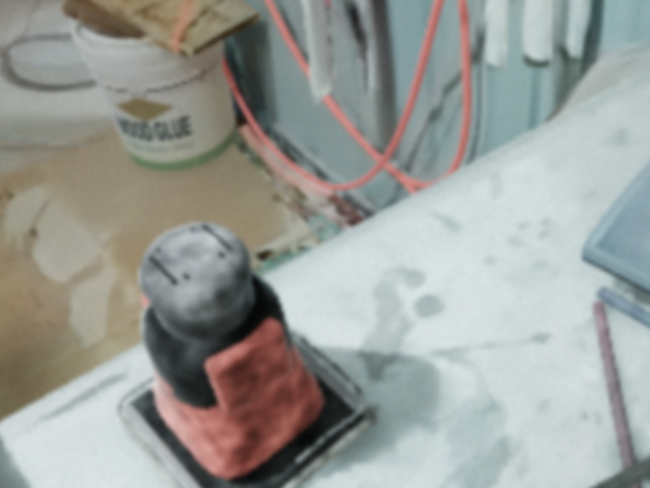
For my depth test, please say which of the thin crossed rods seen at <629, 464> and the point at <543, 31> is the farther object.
point at <543, 31>

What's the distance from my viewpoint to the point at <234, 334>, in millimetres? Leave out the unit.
376

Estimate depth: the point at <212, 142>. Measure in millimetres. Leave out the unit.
1851

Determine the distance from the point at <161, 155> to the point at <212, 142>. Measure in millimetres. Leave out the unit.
116

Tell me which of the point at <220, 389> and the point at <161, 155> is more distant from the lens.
point at <161, 155>

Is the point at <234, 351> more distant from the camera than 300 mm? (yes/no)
yes

